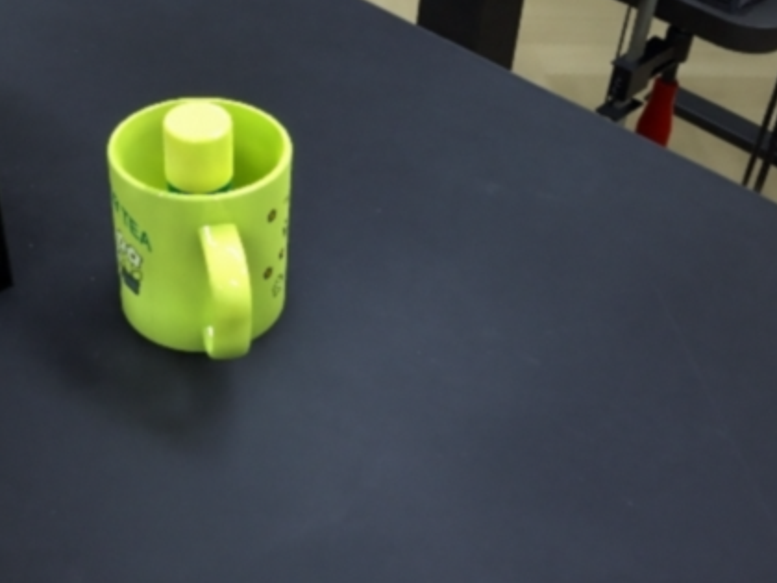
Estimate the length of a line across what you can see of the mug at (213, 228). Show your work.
True size ≈ 8.2 cm
Endpoints: (114, 228), (288, 228)
Size in pixels = 288 − 114 = 174 px
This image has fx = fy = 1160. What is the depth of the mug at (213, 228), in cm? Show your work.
Distance = focal length × true size ÷ size in pixels = 1160 × 8.2 ÷ 174 = 54.7 cm
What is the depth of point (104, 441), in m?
0.522
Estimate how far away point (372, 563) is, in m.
0.475
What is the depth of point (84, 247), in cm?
63.1
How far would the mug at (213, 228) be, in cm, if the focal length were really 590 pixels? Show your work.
Distance = focal length × true size ÷ size in pixels = 590 × 8.2 ÷ 174 = 27.8 cm
